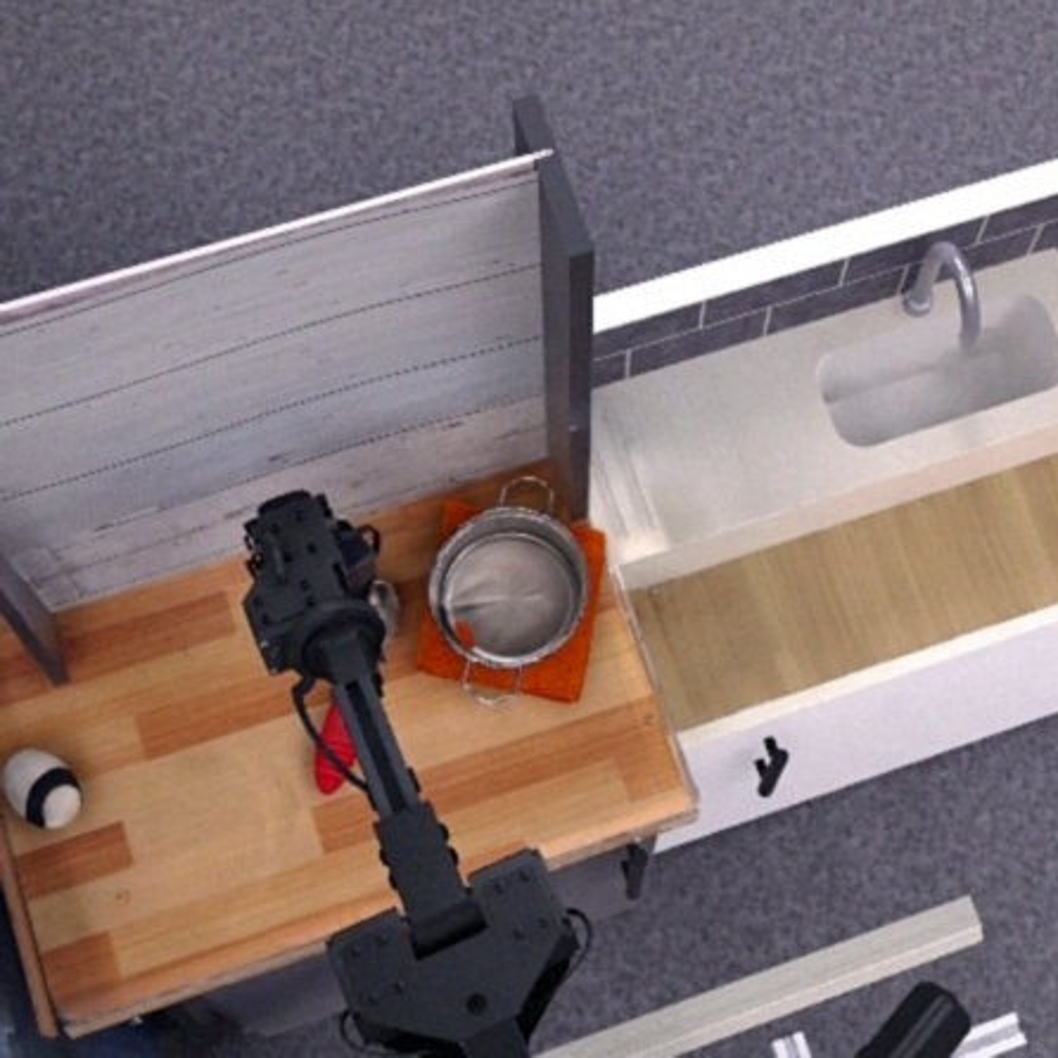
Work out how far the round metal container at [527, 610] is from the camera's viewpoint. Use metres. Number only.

1.36

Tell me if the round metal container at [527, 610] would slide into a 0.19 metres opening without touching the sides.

Yes

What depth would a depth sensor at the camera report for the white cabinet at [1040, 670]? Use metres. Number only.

1.70

